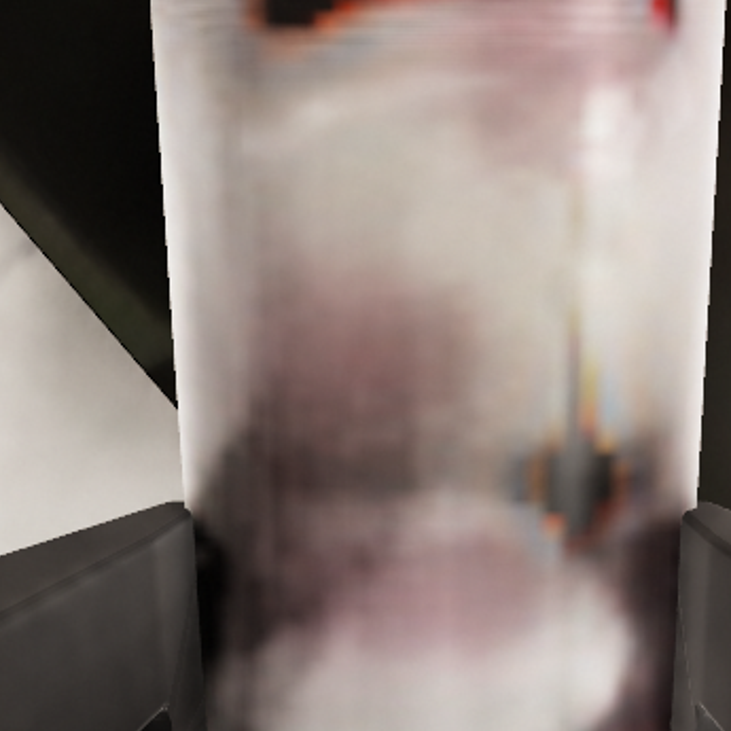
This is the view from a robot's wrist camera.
Pixel (x=138, y=448) is farther from the camera than pixel (x=253, y=501) by 63 millimeters.
The Euclidean distance from pixel (x=26, y=64) to pixel (x=344, y=261) measures 58 millimeters.
In camera coordinates, pixel (x=524, y=452) has a depth of 83 millimeters.
Taking depth into account, pixel (x=253, y=501) and pixel (x=128, y=149) are 52 millimeters apart.
The image puts pixel (x=189, y=662) at a depth of 90 millimeters.
Measured from the camera, pixel (x=26, y=64) is 126 millimeters away.
Weighing pixel (x=344, y=261) against pixel (x=128, y=149) for camera distance, the nearer is pixel (x=344, y=261).
